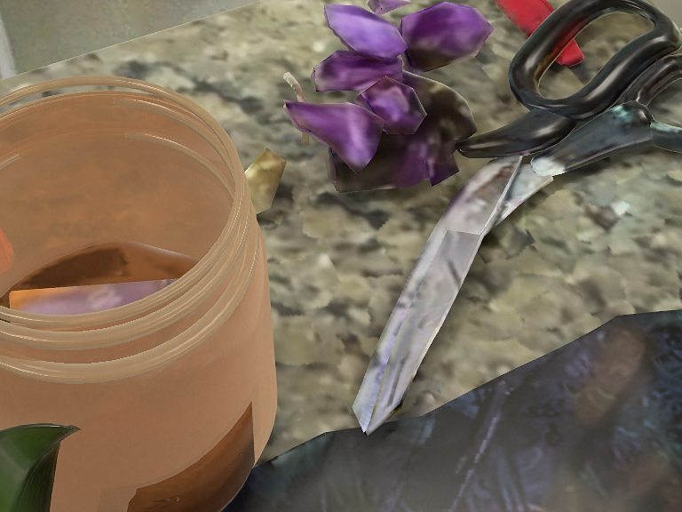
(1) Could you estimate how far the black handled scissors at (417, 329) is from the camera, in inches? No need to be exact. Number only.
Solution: 15
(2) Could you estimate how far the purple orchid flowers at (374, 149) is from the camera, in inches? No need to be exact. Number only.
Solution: 15
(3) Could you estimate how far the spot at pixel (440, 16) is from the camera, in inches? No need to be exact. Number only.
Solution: 17
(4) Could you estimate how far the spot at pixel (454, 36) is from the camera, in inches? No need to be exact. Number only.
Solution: 17
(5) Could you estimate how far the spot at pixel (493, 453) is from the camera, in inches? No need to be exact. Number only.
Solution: 14
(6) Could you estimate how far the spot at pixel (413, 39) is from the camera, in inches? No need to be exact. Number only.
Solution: 17
